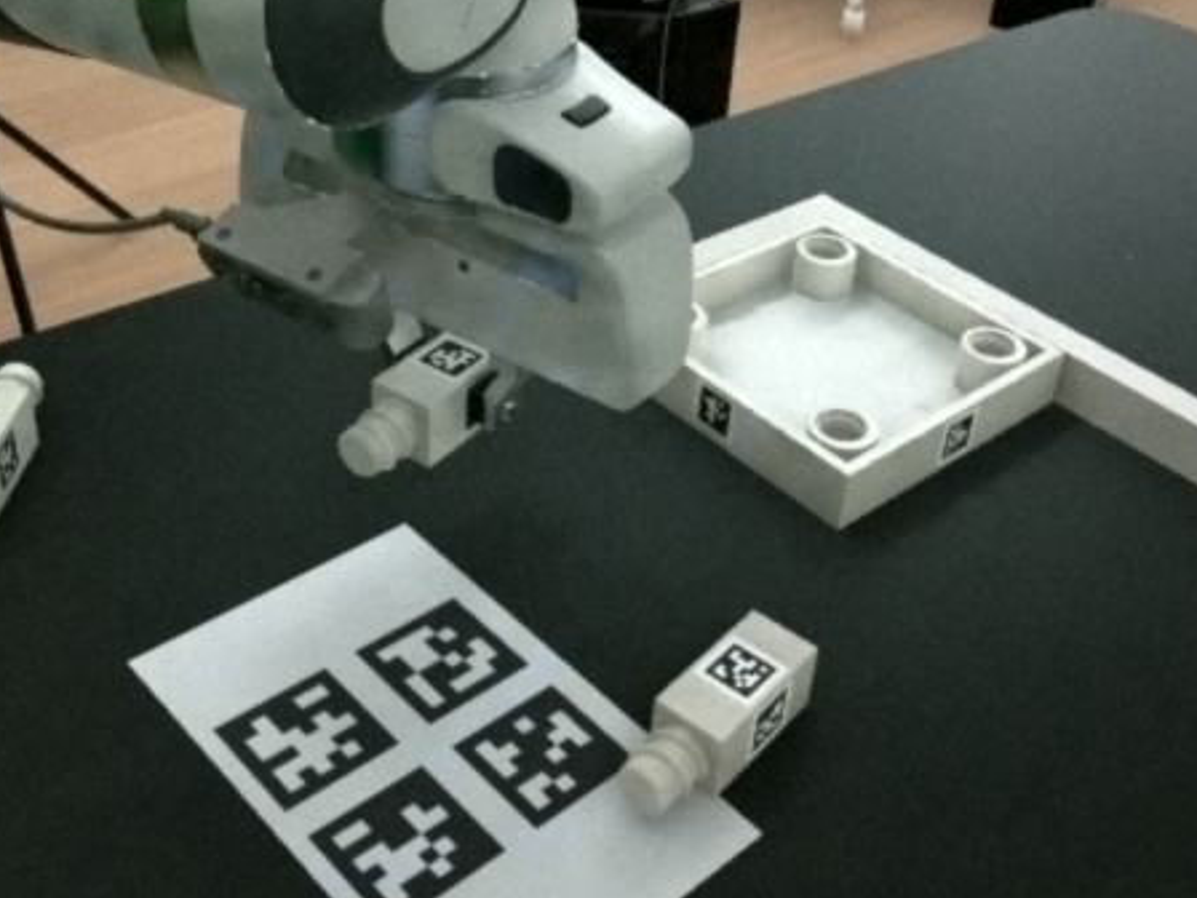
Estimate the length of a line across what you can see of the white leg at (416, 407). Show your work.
True size ~ 4.1 cm
Edge pixels: (389, 369), (448, 452)
Apparent size = sqrt((448 - 389)**2 + (452 - 369)**2) = 102 px
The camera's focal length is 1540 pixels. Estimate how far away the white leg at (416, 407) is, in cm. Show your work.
Distance = focal length * true size / apparent size = 1540 * 4.1 / 102 = 61.9 cm
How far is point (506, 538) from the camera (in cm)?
65.7
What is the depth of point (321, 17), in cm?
40.9
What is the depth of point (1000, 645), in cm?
62.8
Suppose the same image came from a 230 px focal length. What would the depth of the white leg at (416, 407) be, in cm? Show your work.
Distance = focal length * true size / apparent size = 230 * 4.1 / 102 = 9.2 cm
